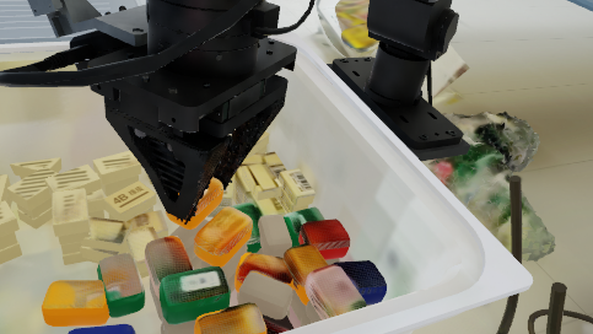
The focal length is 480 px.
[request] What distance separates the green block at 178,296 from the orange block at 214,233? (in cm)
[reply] Approximately 4.6 cm
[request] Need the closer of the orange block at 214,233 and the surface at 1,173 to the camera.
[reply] The orange block at 214,233
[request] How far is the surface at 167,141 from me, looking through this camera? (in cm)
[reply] Approximately 23.2 cm
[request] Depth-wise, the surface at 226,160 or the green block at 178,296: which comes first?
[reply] The green block at 178,296
